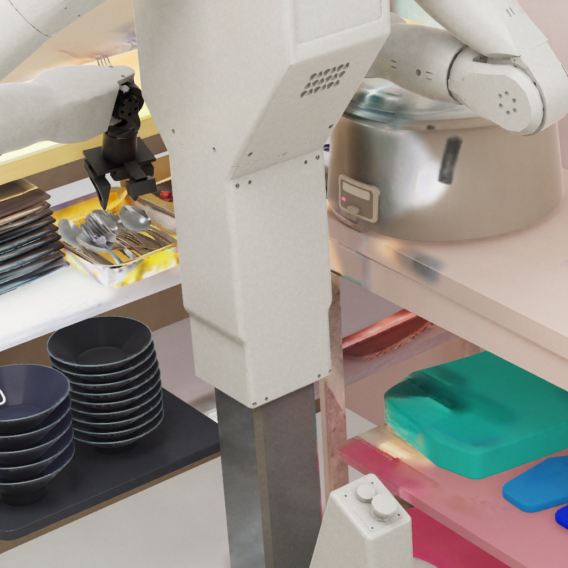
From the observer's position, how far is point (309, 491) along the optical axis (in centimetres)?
312.0

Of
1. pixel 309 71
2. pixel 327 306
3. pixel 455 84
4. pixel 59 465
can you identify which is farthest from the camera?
pixel 59 465

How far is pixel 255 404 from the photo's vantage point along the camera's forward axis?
9.717 ft

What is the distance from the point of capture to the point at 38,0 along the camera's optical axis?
2.578m

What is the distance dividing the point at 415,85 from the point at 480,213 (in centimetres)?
35.0

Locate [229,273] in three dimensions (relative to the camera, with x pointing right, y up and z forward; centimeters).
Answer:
(-8.1, 1.5, 285.8)

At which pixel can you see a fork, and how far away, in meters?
[111,234], 3.309 meters

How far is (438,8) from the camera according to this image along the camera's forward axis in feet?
8.957

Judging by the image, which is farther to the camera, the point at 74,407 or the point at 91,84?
the point at 74,407

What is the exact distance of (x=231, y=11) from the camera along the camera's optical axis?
8.633 ft

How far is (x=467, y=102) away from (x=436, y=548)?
109.3 centimetres

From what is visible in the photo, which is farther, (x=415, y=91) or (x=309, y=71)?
(x=415, y=91)

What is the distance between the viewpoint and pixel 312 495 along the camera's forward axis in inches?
123.12

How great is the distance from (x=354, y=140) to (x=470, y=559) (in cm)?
87.3

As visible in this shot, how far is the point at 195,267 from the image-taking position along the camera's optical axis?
9.627 feet

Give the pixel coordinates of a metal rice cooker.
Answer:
[425,167]

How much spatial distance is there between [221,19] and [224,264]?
39.6cm

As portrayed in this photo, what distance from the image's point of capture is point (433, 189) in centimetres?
309.9

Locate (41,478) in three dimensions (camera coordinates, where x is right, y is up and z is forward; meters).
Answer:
(-0.402, -0.324, 3.176)
